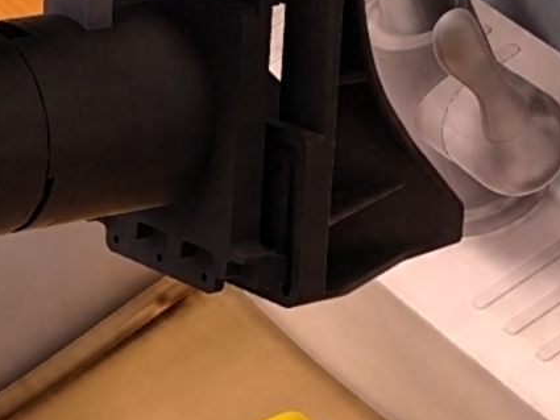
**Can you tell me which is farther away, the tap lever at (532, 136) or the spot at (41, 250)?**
the spot at (41, 250)

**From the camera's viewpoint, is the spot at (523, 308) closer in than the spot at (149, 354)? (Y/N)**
Y

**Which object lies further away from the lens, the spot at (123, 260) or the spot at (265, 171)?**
the spot at (123, 260)

